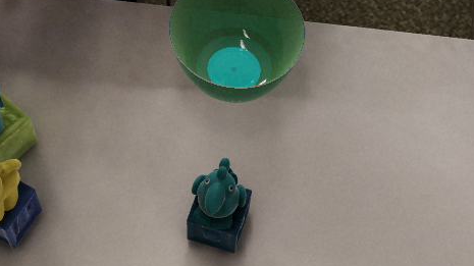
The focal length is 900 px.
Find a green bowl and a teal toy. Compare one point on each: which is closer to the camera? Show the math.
Green bowl: at (251, 57), depth ≈ 106.7 cm
Teal toy: at (224, 188), depth ≈ 87.5 cm
Compare the depths: 87.5 < 106.7
Closer: teal toy
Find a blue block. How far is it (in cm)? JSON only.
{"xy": [214, 235], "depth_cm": 93.6}
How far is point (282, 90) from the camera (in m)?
1.054
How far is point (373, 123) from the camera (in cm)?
103.9
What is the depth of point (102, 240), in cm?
96.5
